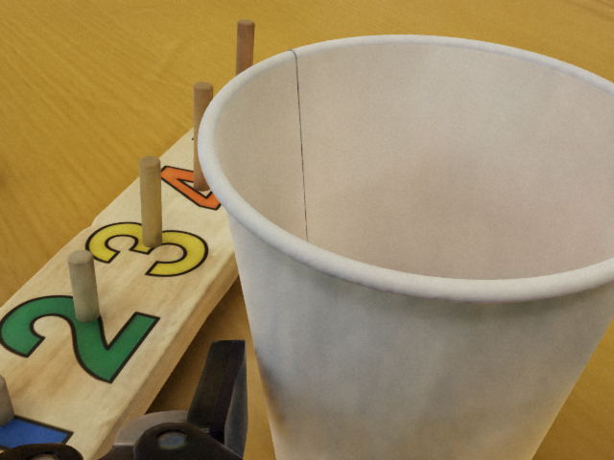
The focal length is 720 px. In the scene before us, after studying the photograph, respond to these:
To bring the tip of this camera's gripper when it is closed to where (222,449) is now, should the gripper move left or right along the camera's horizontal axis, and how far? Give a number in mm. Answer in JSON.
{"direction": "left", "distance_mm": 41}

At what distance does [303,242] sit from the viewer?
103mm

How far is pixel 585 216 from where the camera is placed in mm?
157

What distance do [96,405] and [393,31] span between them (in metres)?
0.341

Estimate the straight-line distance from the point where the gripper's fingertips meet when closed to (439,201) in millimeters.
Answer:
40

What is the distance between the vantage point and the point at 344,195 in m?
0.182

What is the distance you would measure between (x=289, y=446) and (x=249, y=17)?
36.6 cm

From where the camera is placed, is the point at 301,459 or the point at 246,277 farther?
the point at 301,459

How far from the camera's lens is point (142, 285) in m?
0.222

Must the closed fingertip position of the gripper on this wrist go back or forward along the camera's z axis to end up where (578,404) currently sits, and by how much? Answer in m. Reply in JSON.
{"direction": "forward", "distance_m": 0.049}

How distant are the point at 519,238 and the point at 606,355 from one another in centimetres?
8.4

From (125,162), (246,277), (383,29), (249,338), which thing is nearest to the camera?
(246,277)

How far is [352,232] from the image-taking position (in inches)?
7.44

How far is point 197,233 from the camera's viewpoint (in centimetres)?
24.8

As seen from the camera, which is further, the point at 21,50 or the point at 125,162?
the point at 21,50

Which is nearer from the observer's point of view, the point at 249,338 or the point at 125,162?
the point at 249,338

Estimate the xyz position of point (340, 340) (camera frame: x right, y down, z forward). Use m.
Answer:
(0.005, 0.018, 0.115)

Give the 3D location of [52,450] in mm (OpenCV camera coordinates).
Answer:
(-38, 33, 107)

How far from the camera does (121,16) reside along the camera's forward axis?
46.6 cm

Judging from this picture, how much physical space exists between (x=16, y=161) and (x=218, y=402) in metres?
0.235

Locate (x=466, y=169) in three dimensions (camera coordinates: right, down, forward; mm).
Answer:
(40, -15, 178)

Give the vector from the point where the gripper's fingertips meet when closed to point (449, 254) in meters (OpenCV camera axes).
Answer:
(0.009, -0.023, 0.021)

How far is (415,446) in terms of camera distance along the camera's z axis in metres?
0.129

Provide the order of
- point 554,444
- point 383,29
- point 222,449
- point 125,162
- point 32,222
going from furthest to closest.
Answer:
point 383,29
point 125,162
point 32,222
point 554,444
point 222,449

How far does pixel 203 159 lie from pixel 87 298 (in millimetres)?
97

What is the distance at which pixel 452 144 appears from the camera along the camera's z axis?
0.579ft

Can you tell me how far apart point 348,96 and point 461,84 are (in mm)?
27
